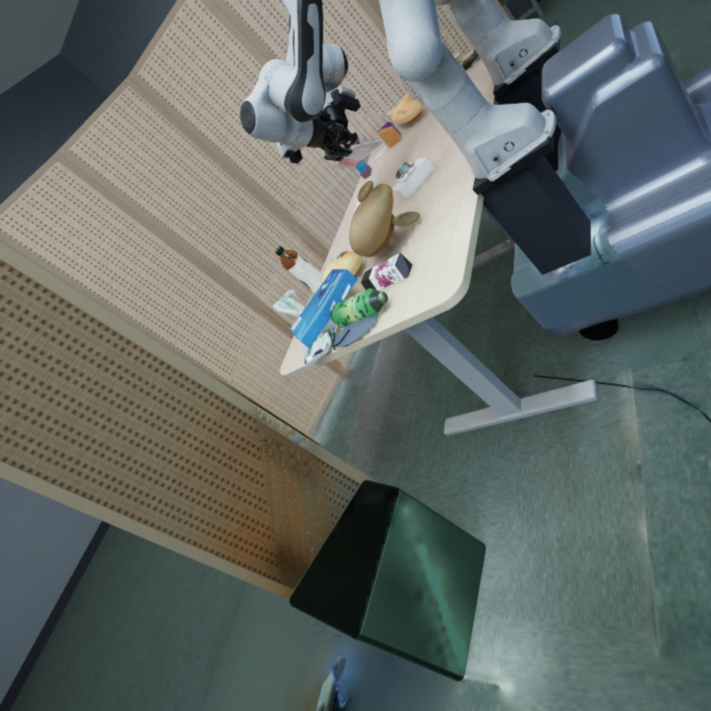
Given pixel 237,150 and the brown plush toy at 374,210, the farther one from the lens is pixel 237,150.
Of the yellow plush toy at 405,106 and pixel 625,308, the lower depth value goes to pixel 625,308.
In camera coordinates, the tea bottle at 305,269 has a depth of 1.59 metres.
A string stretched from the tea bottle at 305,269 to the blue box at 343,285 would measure 0.30 metres.
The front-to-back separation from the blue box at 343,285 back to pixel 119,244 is 0.77 metres.
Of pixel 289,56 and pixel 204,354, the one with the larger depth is pixel 204,354.
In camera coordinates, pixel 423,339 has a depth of 1.49 metres.
